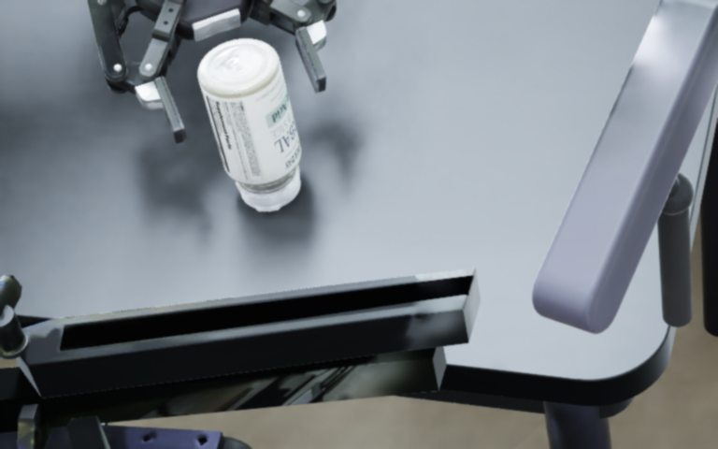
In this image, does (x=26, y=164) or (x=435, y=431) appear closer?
(x=26, y=164)

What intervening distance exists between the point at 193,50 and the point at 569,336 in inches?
14.59

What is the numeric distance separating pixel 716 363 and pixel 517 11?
795mm

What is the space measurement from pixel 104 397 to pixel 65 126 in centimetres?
27.0

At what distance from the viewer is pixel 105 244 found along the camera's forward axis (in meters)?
1.183

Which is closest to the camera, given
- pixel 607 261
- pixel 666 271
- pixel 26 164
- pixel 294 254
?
pixel 607 261

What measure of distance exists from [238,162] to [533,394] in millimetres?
230

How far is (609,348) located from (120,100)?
39.8 cm

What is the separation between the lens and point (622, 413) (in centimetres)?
193.8

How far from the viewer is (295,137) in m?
1.155

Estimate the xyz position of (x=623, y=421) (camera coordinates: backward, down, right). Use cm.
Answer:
(-193.2, 20.2, 27.1)

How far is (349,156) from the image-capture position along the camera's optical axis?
3.946ft

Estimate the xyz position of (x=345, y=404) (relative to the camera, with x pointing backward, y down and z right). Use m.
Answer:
(-2.002, 0.192, -0.014)

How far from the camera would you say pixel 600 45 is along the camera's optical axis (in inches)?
48.71

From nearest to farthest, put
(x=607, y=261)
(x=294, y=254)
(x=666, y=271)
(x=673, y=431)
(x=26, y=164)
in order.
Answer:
(x=607, y=261) < (x=666, y=271) < (x=294, y=254) < (x=26, y=164) < (x=673, y=431)

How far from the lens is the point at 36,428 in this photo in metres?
1.057

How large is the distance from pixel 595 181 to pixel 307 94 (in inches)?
15.73

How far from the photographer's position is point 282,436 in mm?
1986

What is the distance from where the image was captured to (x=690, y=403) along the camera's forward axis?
1934 millimetres

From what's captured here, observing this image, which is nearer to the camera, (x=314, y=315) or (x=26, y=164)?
(x=314, y=315)

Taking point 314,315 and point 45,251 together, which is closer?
point 314,315

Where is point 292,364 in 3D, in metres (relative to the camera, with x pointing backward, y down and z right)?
(-1.038, 0.077, -0.037)

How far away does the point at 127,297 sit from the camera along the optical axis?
1149mm
